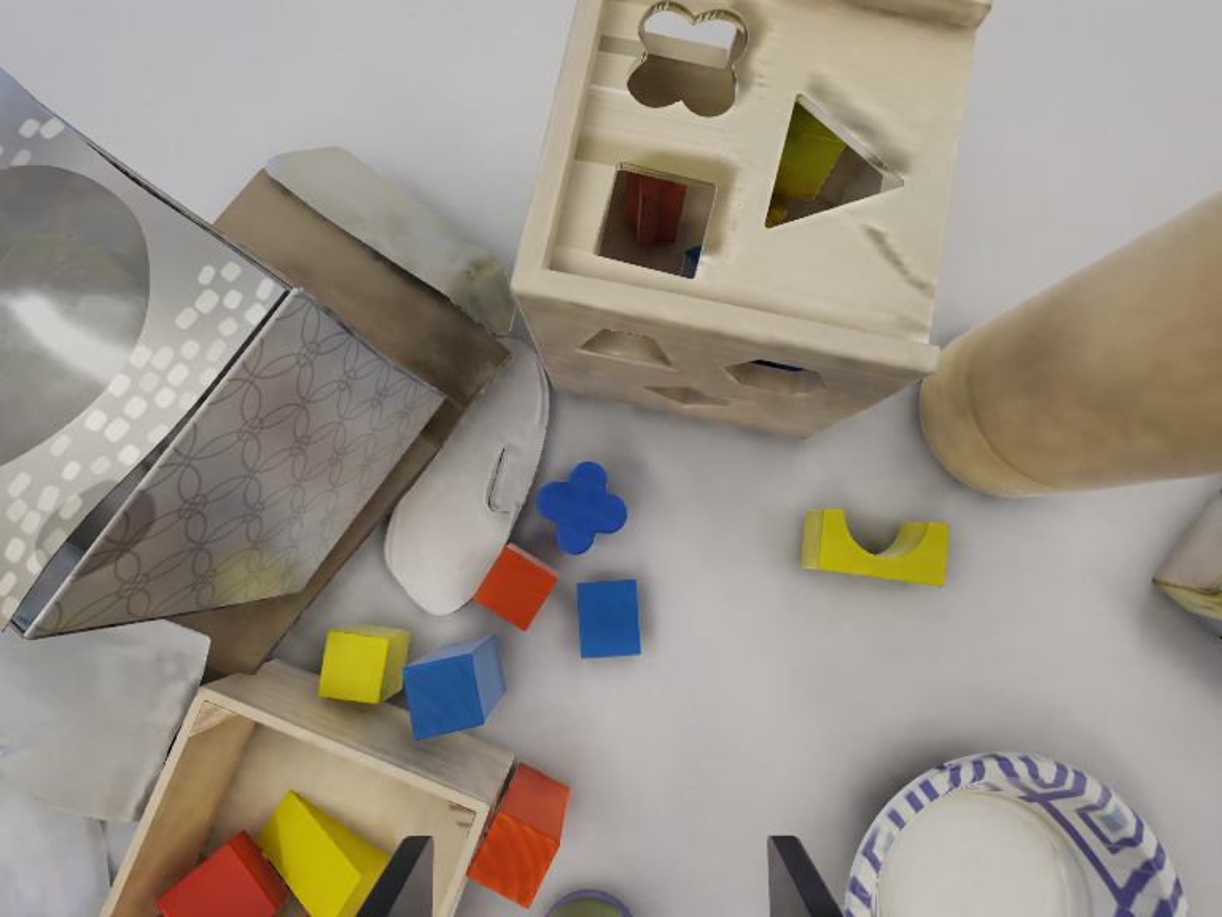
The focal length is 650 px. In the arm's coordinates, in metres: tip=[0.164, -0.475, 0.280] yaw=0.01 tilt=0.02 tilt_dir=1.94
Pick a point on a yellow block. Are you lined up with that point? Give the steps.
Yellow block: pixel (369, 672)
Going straight down, the gripper lands at: (609, 682)
Gap right in the picture ≈ -0.111 m
Gap up in the picture ≈ 0.012 m
Picture right, in the arm's axes = (cos(yaw), sin(yaw)) = (cos(0.01), sin(0.01)) = (1.000, 0.010)
Picture up, in the arm's axes = (-sin(yaw), cos(yaw)) = (-0.010, 1.000)
Move = gap right · picture right + gap up · picture up = -0.111 · (1.000, 0.010) + 0.012 · (-0.010, 1.000) = (-0.111, 0.011) m
Goal = tip + move = (0.164, -0.475) + (-0.111, 0.011) = (0.053, -0.464) m
Distance to move = √((-0.111)² + 0.011²) = 0.112 m
Lined up (within 0.02 m)? 0.112 ≥ 0.02, so no
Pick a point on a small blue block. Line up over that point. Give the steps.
Small blue block: pixel (619, 612)
Going straight down, the gripper lands at: (609, 682)
Gap right in the picture ≈ 0.005 m
Gap up in the picture ≈ 0.038 m
Picture right, in the arm's axes = (cos(yaw), sin(yaw)) = (cos(0.01), sin(0.01)) = (1.000, 0.010)
Picture up, in the arm's axes = (-sin(yaw), cos(yaw)) = (-0.010, 1.000)
Move = gap right · picture right + gap up · picture up = 0.005 · (1.000, 0.010) + 0.038 · (-0.010, 1.000) = (0.005, 0.038) m
Goal = tip + move = (0.164, -0.475) + (0.005, 0.038) = (0.169, -0.437) m
Distance to move = √(0.005² + 0.038²) = 0.038 m
Lined up before moving (within 0.02 m)? 0.038 ≥ 0.02, so no
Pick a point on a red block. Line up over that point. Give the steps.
Red block: pixel (521, 854)
Going straight down, the gripper lands at: (609, 682)
Gap right in the picture ≈ -0.036 m
Gap up in the picture ≈ -0.054 m
Picture right, in the arm's axes = (cos(yaw), sin(yaw)) = (cos(0.01), sin(0.01)) = (1.000, 0.010)
Picture up, in the arm's axes = (-sin(yaw), cos(yaw)) = (-0.010, 1.000)
Move = gap right · picture right + gap up · picture up = -0.036 · (1.000, 0.010) + (-0.054) · (-0.010, 1.000) = (-0.035, -0.054) m
Goal = tip + move = (0.164, -0.475) + (-0.035, -0.054) = (0.129, -0.529) m
Distance to move = √((-0.035)² + (-0.054)²) = 0.064 m
Lined up before moving (within 0.02 m)? 0.064 ≥ 0.02, so no
